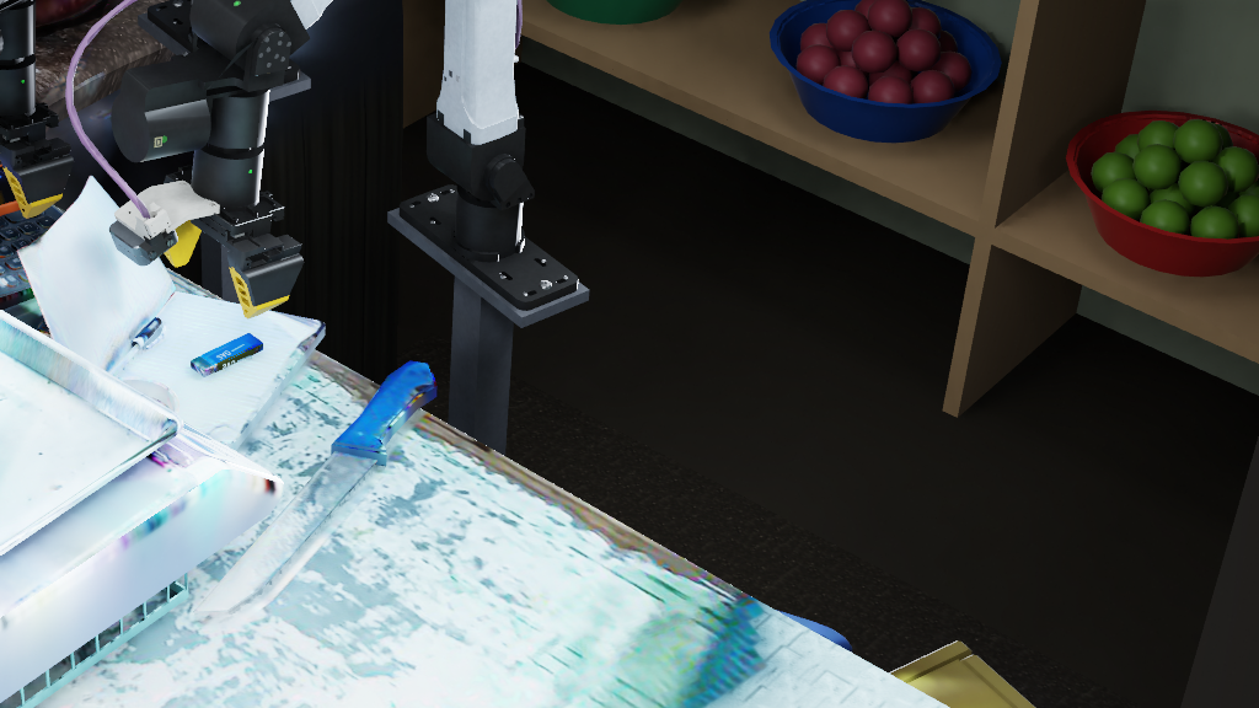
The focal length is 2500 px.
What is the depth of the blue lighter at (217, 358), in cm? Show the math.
True size ≈ 6.6 cm
Opposite edges: (194, 370), (259, 339)
Size in the image = √((259 - 194)² + (370 - 339)²) = 72 px
Distance = focal length · true size / size in the image = 2500 · 6.6 / 72 = 229.2 cm
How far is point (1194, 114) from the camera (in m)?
3.442
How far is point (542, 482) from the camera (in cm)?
211.7
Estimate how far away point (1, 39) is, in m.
2.186
